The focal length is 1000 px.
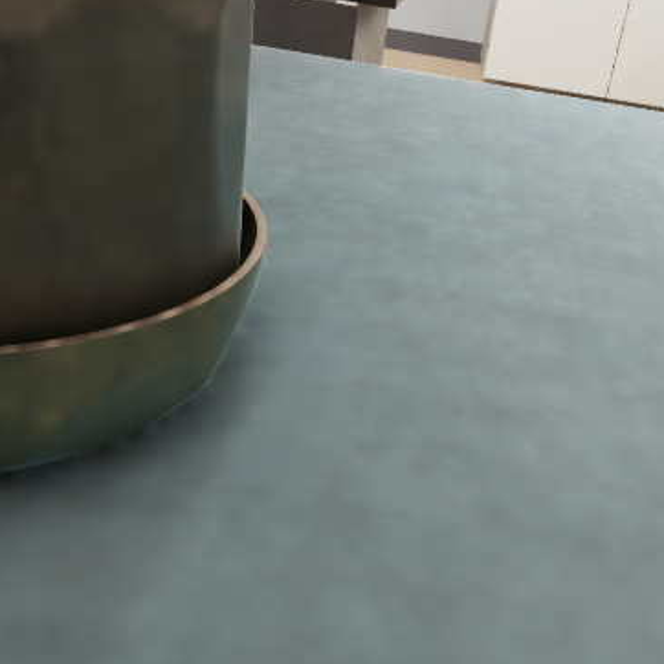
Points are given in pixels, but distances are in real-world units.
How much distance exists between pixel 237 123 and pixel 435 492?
5.2cm

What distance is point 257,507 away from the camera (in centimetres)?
11.6

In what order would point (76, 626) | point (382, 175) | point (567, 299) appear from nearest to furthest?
point (76, 626) < point (567, 299) < point (382, 175)

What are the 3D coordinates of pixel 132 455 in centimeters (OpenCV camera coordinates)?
(-2.4, 1.5, 12.2)

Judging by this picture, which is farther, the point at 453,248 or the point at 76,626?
the point at 453,248

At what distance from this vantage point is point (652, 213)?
0.23 meters

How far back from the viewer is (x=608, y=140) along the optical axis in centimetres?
28.5

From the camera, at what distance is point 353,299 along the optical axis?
168 millimetres

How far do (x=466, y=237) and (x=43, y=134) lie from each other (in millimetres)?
115

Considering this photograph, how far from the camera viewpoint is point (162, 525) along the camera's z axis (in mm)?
112

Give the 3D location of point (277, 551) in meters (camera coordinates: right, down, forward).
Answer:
(-0.006, 0.024, 0.110)

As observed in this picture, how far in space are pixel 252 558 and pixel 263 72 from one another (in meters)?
0.22

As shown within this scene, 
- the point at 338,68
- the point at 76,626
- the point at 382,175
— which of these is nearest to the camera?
the point at 76,626

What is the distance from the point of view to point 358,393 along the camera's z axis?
141 millimetres

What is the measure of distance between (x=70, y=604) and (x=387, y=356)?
2.60 inches

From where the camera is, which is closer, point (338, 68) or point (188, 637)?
point (188, 637)

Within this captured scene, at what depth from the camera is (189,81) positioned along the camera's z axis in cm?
10.9

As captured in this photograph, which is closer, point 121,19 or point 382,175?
point 121,19

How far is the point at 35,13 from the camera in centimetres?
9.5

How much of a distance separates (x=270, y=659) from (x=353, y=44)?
0.39m

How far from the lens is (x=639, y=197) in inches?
9.44

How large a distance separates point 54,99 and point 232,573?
51mm

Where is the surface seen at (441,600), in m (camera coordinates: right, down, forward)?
(0.012, 0.028, 0.105)
